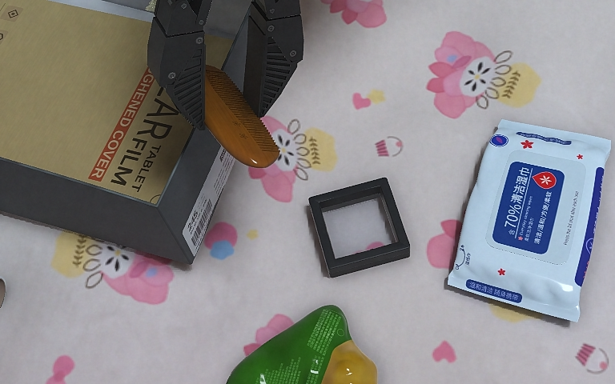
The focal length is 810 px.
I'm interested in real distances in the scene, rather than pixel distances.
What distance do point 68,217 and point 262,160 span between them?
0.224 meters

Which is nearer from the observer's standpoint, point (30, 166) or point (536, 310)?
point (30, 166)

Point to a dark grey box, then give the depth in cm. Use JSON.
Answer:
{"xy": [182, 210], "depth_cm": 61.0}

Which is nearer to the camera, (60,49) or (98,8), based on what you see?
(60,49)

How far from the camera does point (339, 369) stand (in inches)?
24.09

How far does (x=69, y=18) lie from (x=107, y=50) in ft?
0.193

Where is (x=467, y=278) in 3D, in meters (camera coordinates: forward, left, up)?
(0.649, -0.128, -0.069)

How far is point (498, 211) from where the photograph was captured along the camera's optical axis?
25.87 inches

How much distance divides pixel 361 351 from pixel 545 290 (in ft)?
0.494

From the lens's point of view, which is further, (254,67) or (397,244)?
(397,244)

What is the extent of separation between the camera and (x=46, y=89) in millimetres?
718

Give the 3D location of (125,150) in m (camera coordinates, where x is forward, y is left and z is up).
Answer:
(0.679, 0.153, 0.035)

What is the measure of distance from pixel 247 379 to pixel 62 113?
0.924ft

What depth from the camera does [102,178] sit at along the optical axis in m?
0.665

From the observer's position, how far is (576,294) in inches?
24.52

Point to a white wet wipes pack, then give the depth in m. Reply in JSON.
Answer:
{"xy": [496, 255], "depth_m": 0.642}

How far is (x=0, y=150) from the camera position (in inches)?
26.98

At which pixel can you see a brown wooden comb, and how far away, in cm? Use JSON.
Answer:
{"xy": [233, 137], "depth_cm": 51.2}

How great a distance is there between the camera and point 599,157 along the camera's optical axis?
667mm

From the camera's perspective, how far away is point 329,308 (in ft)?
2.139
